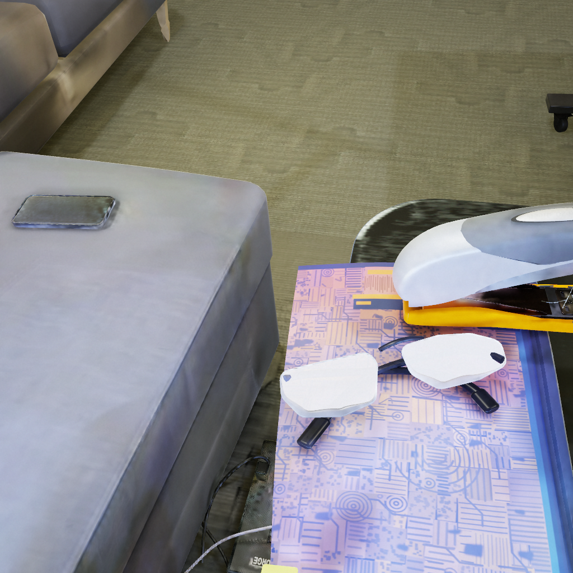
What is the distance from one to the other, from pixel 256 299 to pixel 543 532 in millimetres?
847

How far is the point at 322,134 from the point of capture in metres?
1.939

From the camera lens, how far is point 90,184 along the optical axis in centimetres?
111.0

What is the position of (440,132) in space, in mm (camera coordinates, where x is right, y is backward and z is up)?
(471, -1910, 471)

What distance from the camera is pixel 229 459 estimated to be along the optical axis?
1.198 metres

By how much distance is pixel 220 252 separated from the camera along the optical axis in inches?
38.05

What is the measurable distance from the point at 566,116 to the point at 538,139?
98 millimetres

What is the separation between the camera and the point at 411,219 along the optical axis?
550 mm

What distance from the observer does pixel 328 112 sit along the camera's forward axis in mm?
2023

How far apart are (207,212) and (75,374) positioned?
0.352 meters

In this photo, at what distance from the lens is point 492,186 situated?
1717mm

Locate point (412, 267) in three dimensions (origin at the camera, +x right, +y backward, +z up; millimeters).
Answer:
(75, -372, 11)

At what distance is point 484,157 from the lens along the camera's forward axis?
1.810 m

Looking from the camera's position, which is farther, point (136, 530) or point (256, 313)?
point (256, 313)

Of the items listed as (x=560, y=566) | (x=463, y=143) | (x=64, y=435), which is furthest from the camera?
(x=463, y=143)

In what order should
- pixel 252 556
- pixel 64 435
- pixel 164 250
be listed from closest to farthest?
pixel 64 435 < pixel 164 250 < pixel 252 556

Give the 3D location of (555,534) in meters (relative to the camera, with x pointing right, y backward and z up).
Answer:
(0.132, -0.307, -0.122)

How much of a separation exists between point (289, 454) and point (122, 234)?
0.732 meters

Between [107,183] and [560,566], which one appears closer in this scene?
[560,566]

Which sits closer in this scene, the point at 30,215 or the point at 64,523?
the point at 64,523

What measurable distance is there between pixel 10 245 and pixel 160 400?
1.340ft

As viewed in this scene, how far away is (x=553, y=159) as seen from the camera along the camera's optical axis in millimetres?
1785

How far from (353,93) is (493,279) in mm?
1844
